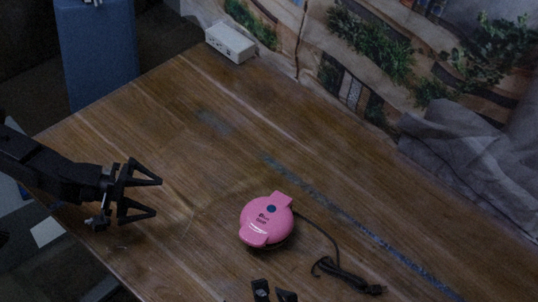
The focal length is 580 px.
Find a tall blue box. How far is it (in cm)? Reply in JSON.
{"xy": [86, 40], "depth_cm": 236.6}
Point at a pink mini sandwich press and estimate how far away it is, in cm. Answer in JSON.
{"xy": [260, 217], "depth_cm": 129.0}
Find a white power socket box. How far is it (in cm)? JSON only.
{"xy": [228, 47], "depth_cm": 167.4}
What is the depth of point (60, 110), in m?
2.672
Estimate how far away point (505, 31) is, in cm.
110.9
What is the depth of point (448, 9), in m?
1.183
